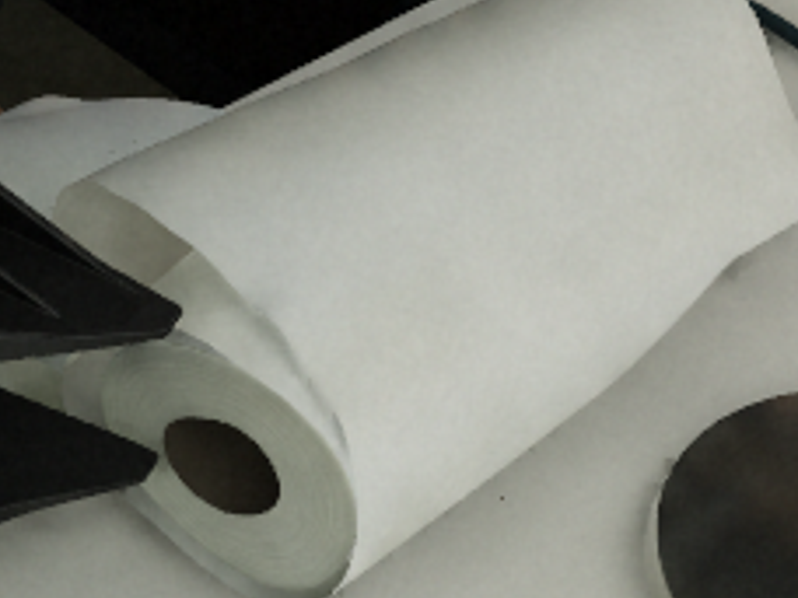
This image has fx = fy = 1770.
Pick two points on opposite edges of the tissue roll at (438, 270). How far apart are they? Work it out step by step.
Real size ≈ 15.3 cm
Opposite edges: (337, 66), (528, 449)
Apparent size = √((528 - 337)² + (449 - 66)²) = 428 px
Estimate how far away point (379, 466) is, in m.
0.540
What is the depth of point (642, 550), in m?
0.620
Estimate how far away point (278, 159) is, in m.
0.585
